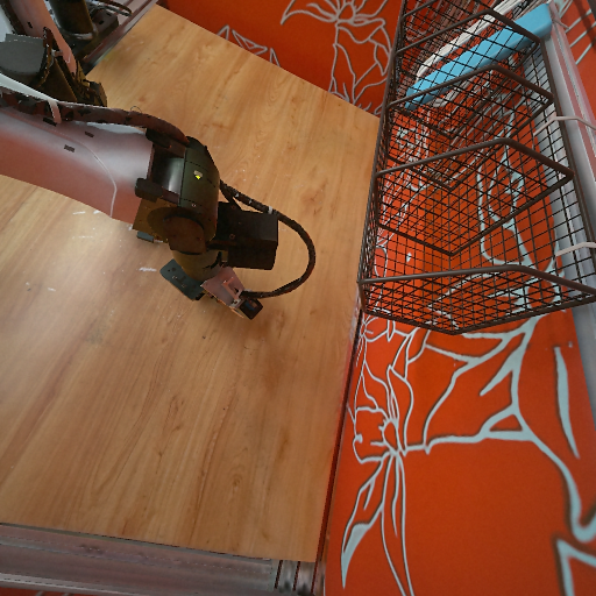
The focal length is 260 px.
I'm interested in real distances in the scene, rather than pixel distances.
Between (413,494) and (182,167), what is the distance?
0.426 m

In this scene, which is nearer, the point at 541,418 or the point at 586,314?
the point at 586,314

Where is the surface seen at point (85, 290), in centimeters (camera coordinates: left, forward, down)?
(35.2, 42.4, -1.3)

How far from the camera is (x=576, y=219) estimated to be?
0.209 meters

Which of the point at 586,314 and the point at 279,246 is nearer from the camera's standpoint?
the point at 586,314

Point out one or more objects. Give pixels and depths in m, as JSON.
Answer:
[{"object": "light blue box", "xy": [534, 18], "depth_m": 0.292}, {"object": "black wire basket", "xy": [391, 105], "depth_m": 0.279}]

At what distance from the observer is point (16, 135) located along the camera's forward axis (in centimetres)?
15.9

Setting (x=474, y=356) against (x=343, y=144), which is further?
(x=343, y=144)

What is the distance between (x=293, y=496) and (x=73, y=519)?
30.1 centimetres

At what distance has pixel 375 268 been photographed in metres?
0.594

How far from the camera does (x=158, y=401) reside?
1.329 feet

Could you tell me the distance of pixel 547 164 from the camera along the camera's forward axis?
20.0cm

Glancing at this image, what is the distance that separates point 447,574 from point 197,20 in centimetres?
126.1

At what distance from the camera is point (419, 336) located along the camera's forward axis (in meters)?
0.381

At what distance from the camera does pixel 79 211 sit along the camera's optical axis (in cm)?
46.1

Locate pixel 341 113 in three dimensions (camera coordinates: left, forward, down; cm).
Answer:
(-13.1, 76.8, -55.4)

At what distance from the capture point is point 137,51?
0.615 m

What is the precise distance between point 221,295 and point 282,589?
0.459m
